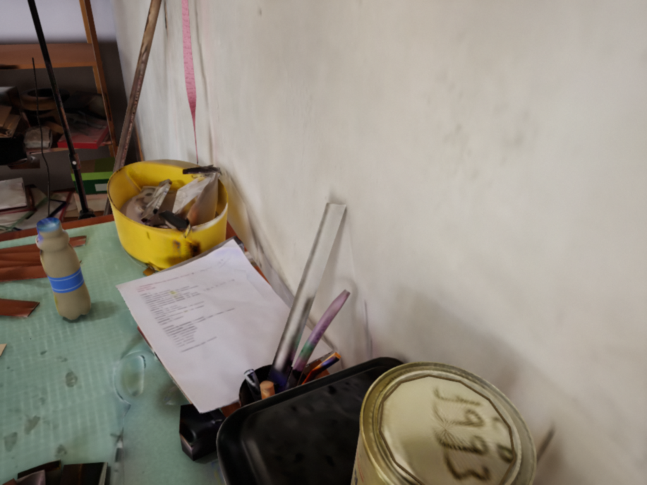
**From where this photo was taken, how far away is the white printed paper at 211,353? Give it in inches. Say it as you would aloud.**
Twenty-five inches.

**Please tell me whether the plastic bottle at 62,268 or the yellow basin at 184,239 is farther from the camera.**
The yellow basin.

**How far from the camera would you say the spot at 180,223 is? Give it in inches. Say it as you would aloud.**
Thirty-three inches.

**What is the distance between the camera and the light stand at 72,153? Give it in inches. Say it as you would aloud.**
Sixty-five inches.

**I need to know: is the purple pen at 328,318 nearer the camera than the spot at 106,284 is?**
Yes.

